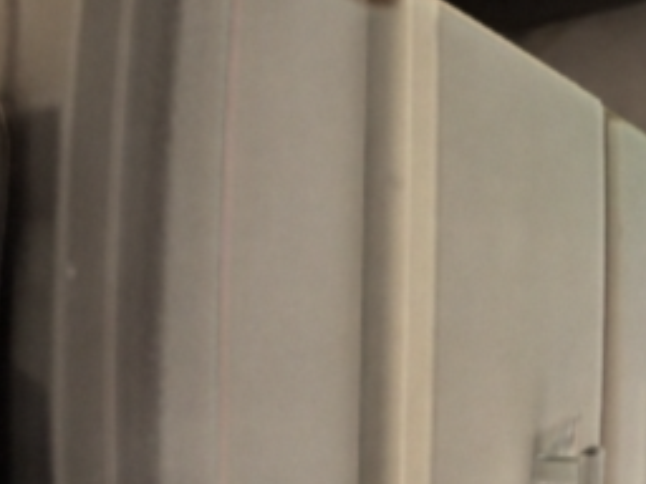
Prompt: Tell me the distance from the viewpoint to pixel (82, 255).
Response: About 11.8 centimeters.

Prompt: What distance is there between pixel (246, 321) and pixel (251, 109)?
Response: About 4.1 centimeters.

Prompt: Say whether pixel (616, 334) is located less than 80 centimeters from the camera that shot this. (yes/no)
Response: Yes.

